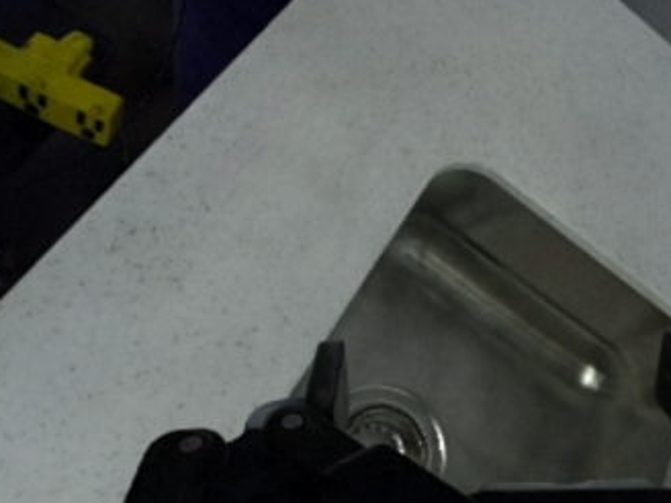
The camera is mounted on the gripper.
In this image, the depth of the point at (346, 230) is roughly 38.9 centimeters.
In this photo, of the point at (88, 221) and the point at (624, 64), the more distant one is the point at (624, 64).
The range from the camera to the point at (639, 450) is 44.9 centimeters.
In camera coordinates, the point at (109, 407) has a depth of 31.3 centimeters.
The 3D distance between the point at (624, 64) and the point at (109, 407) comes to 49.9 centimeters.
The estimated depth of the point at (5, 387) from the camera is 30.6 centimeters.
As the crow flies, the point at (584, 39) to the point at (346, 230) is 30.3 centimeters.
